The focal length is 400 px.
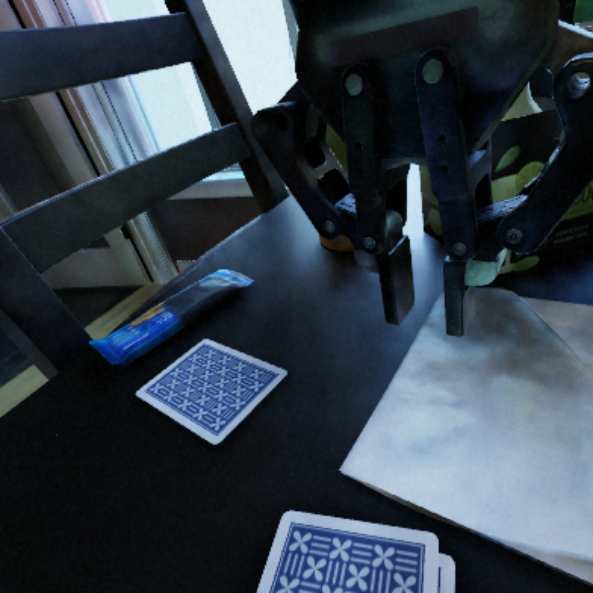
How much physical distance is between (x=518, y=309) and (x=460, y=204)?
146 mm

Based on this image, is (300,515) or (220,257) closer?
(300,515)

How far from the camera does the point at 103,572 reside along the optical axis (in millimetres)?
177

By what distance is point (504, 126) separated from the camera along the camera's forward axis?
0.232m

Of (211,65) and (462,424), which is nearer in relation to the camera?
(462,424)

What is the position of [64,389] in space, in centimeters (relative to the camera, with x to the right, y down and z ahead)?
(-16.9, 6.9, 30.3)

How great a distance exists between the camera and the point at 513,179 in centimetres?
24.8

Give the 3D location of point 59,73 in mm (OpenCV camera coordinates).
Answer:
(-219, -207, 395)

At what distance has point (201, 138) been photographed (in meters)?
0.516

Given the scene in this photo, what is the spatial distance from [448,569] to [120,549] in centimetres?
14.5

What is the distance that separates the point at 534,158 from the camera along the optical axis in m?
0.241

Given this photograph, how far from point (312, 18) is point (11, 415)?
0.313 meters

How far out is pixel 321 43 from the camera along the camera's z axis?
0.134 meters

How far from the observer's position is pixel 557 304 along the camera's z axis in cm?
24.0

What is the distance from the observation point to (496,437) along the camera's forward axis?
0.581 ft

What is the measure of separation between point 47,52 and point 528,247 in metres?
0.449

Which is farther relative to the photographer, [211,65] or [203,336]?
[211,65]
